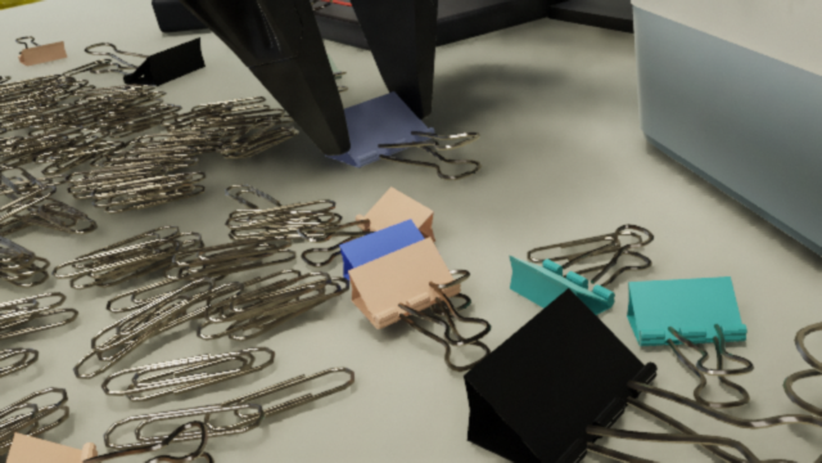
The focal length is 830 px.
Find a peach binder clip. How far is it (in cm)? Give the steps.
Location: (393, 206)
Opposite edges: (303, 239), (431, 209)
Size in the image = sqrt((431 - 303)^2 + (239 - 209)^2) = 131 px
Physical size: about 3.3 cm
Distance = focal length * physical size / size in the image = 830 * 3.3 / 131 = 20.9 cm
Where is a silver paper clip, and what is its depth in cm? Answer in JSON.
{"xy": [45, 216], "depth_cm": 22.9}
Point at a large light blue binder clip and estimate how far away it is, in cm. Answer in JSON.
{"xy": [383, 138], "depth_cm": 26.6}
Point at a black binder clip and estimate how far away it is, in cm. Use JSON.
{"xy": [558, 365], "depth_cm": 14.4}
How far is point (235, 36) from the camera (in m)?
0.249
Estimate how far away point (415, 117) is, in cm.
27.6
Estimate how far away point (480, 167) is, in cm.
24.6
